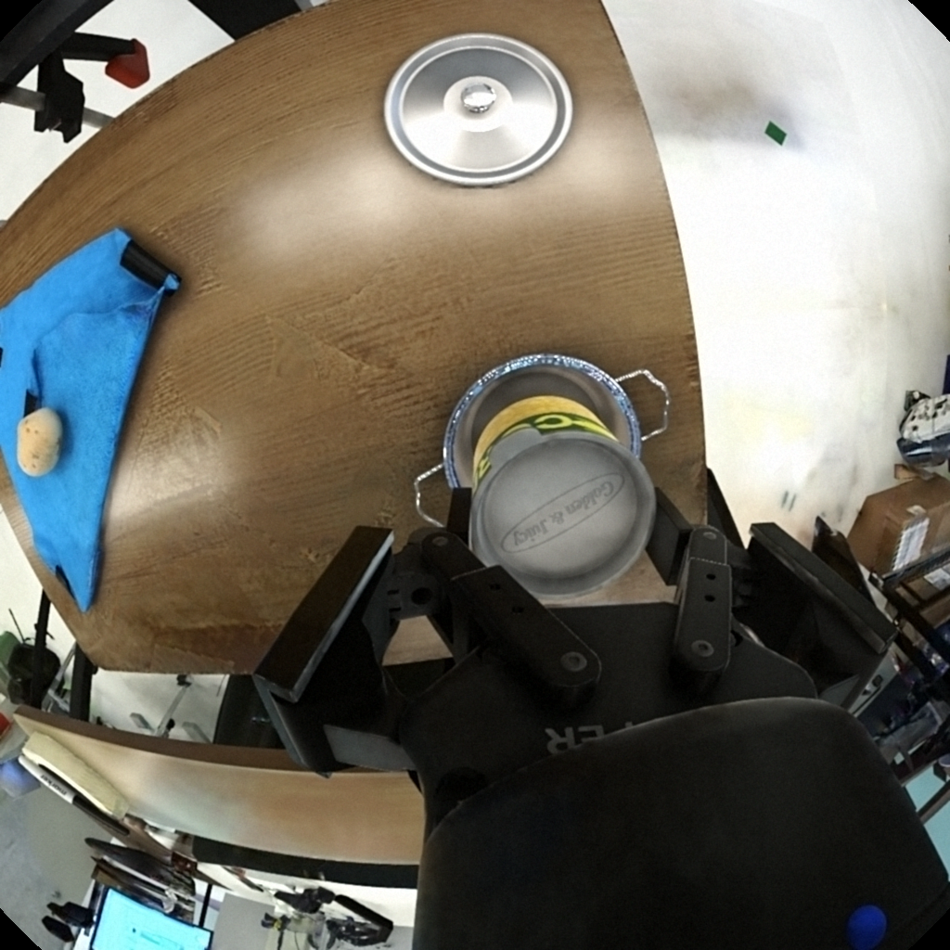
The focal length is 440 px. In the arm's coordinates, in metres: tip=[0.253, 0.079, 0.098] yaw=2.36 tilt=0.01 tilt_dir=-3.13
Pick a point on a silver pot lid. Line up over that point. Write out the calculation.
Silver pot lid: pixel (483, 80)
Spot straight below the gripper: (545, 473)
Error right in the image ≈ -0.026 m
Error up in the image ≈ 0.201 m
Image right, in the arm's axes = (cos(yaw), sin(yaw)) = (cos(2.36), sin(2.36)) = (-0.710, 0.704)
Image up, in the arm's axes = (-sin(yaw), cos(yaw)) = (-0.704, -0.710)
Move = error right · image right + error up · image up = -0.026 · (-0.710, 0.704) + 0.201 · (-0.704, -0.710) = (-0.123, -0.161) m
Target = tip + move = (0.253, 0.079) + (-0.123, -0.161) = (0.130, -0.082) m
Distance to move = √((-0.123)² + (-0.161)²) = 0.203 m
Lined up already (within 0.02 m)? 0.203 ≥ 0.02, so no
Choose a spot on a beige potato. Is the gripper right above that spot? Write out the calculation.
Beige potato: pixel (42, 439)
Spot straight below the gripper: (545, 473)
Error right in the image ≈ -0.337 m
Error up in the image ≈ 0.021 m
Image right, in the arm's axes = (cos(yaw), sin(yaw)) = (cos(2.36), sin(2.36)) = (-0.710, 0.704)
Image up, in the arm's axes = (-sin(yaw), cos(yaw)) = (-0.704, -0.710)
Move = error right · image right + error up · image up = -0.337 · (-0.710, 0.704) + 0.021 · (-0.704, -0.710) = (0.224, -0.252) m
Target = tip + move = (0.253, 0.079) + (0.224, -0.252) = (0.477, -0.173) m
Distance to move = √(0.224² + (-0.252)²) = 0.337 m
Lined up (within 0.02 m)? 0.337 ≥ 0.02, so no
